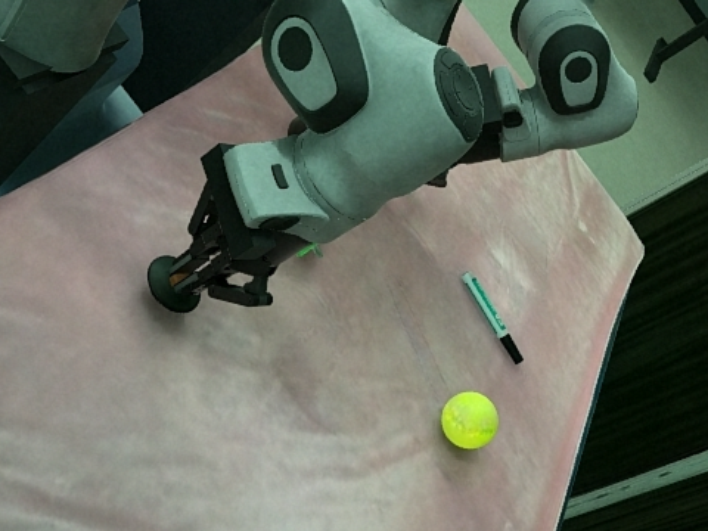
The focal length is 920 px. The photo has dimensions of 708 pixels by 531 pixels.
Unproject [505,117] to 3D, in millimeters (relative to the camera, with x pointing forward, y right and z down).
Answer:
(1118, 184, -180)

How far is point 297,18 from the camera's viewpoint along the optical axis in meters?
0.674

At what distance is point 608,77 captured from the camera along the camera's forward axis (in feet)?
3.661

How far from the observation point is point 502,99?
1107mm

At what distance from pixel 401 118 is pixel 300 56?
0.090 m

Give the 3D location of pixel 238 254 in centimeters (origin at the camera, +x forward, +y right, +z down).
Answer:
(71.8, -9.0, -0.9)

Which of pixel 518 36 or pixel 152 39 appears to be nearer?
pixel 518 36

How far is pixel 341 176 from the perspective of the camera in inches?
27.79

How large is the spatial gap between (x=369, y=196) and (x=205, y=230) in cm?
18.6

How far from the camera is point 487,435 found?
1079 mm

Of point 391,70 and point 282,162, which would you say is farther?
point 282,162

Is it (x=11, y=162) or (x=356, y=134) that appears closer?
(x=356, y=134)

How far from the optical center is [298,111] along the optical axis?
0.698 metres

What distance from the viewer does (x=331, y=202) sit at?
2.356ft

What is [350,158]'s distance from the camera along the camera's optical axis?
69.3cm

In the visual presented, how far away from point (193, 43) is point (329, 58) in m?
0.788

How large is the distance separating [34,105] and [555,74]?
0.589 meters
